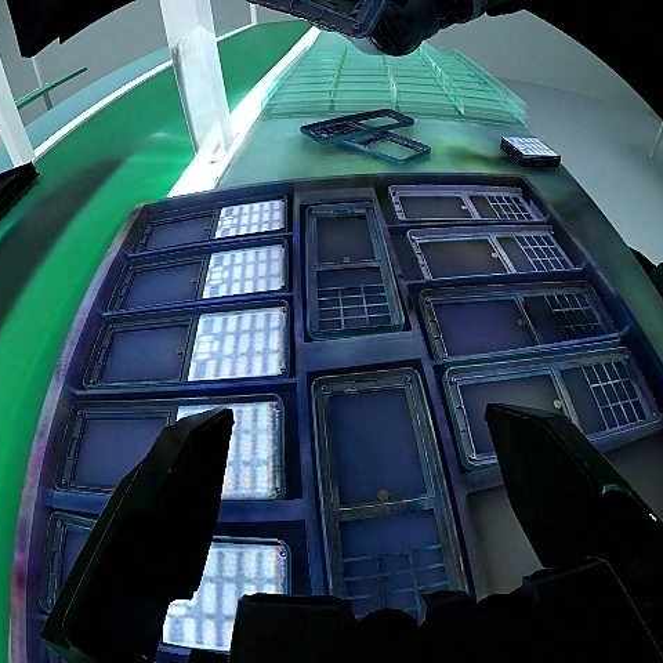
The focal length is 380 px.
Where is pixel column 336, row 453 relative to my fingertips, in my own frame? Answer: left by 0.4 in, down by 2.1 in, forward by 1.9 in
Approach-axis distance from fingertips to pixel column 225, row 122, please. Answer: 13.9 in
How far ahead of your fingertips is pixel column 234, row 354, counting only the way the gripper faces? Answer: 3.8 in
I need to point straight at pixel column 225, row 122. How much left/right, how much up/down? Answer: left by 5.4 in, up by 6.3 in
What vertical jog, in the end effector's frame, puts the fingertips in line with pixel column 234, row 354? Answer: down by 0.9 in
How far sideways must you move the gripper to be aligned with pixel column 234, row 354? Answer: left by 2.6 in
